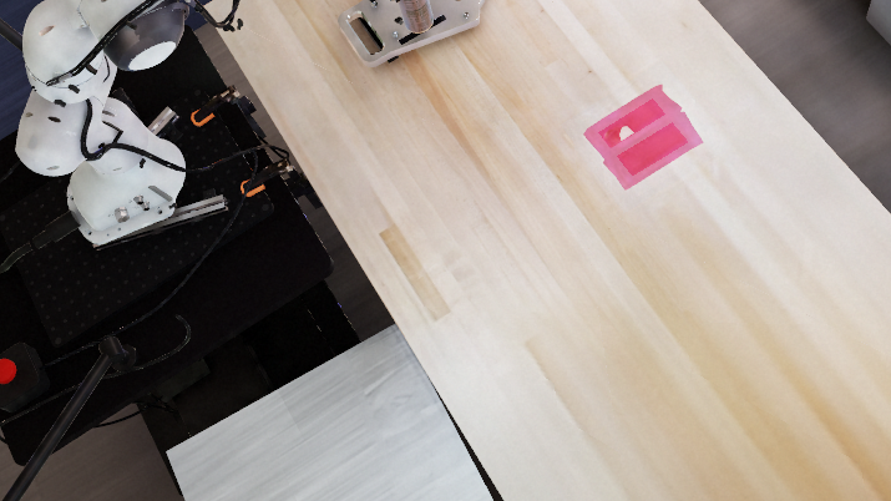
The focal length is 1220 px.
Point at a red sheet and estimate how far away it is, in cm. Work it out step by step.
Location: (672, 151)
Opposite edges: (590, 170), (698, 102)
Size in the image = sqrt((698 - 590)^2 + (170 - 102)^2) = 128 px
Real size: about 21.6 cm
Depth = focal length * real size / size in the image = 1220 * 21.6 / 128 = 205.9 cm
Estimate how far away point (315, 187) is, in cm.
217.8
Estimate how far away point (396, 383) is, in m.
2.008
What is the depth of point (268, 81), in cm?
229.3
